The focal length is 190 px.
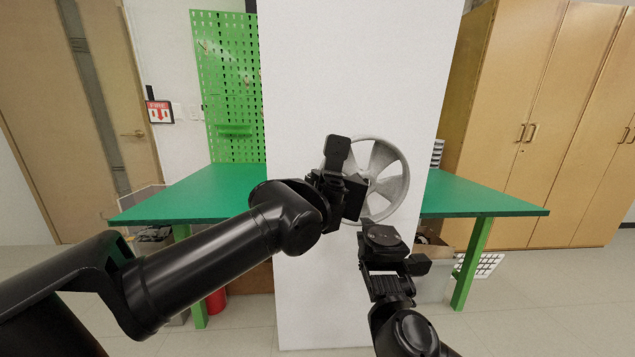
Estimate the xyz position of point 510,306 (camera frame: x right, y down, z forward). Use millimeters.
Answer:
(1332, 886, 1317)

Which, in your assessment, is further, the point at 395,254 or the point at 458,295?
the point at 458,295

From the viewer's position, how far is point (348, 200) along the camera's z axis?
15.84 inches

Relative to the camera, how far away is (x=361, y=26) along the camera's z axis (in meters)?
0.57

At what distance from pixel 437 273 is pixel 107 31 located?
282.4 cm

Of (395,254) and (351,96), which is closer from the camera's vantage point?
(395,254)

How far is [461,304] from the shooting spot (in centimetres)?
125.1

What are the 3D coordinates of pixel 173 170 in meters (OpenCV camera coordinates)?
(-1.289, -0.069, 1.702)

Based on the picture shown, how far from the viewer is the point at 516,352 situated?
41.50 inches

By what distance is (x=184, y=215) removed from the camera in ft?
2.40

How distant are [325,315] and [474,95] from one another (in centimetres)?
176.2

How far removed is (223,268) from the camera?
0.717 feet

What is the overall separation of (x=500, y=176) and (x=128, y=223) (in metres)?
2.41

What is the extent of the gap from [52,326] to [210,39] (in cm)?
161.1

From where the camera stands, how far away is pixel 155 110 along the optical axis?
5.015 ft

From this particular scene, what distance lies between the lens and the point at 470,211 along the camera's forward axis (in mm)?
814

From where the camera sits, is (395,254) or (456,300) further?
(456,300)

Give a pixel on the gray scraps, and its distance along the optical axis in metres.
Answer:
(147,234), 0.944 metres
